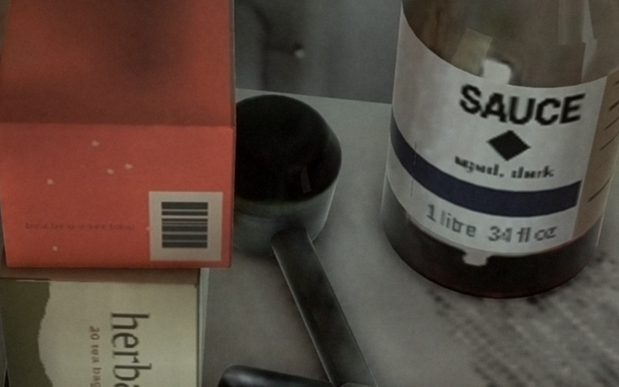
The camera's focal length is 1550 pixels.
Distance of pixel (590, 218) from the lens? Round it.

Estimated at 0.64 m.

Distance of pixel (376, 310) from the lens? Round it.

Estimated at 0.64 m.

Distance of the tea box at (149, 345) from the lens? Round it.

Estimated at 0.56 m.

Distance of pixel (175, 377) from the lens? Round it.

Estimated at 0.57 m.

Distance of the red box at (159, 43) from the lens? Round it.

Estimated at 0.52 m.

